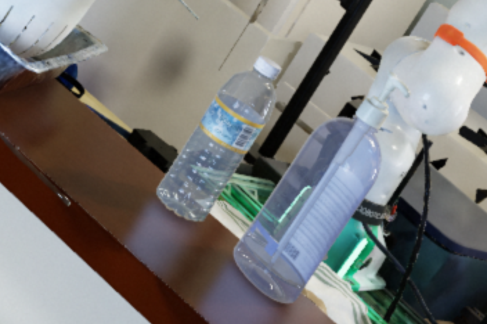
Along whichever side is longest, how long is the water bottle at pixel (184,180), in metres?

0.18

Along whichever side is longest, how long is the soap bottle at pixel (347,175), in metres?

0.21

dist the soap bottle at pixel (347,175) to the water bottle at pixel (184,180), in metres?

0.20

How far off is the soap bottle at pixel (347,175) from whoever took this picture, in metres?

1.69

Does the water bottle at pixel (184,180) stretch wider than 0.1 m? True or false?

False

